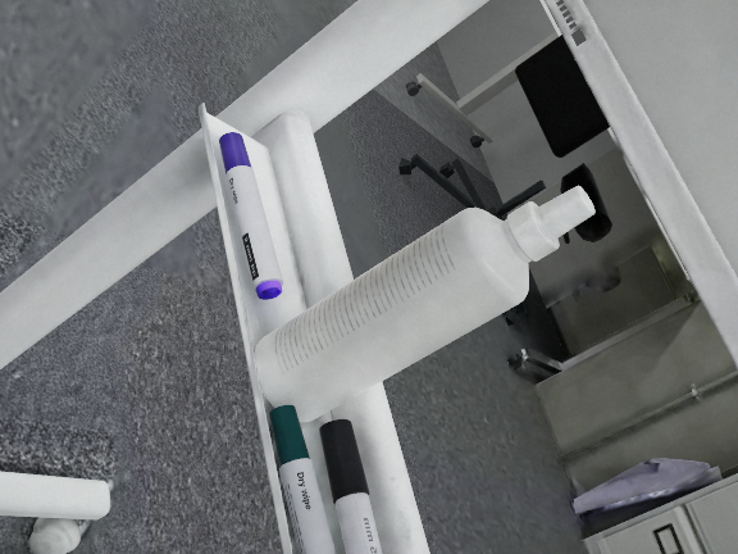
Q1. camera to the white bottle at (408, 319) distance pls
Use a full sentence.
A1. The range from the camera to the white bottle at (408, 319) is 0.385 meters.

Q2. camera to the white marker at (263, 243) distance pls
Use a full sentence.
A2. The range from the camera to the white marker at (263, 243) is 0.471 meters.

Q3. camera to the spot at (315, 458) distance pls
Use a full sentence.
A3. The range from the camera to the spot at (315, 458) is 0.434 meters.

Q4. camera to the spot at (221, 216) distance pls
Use a full sentence.
A4. The range from the camera to the spot at (221, 216) is 0.477 meters.

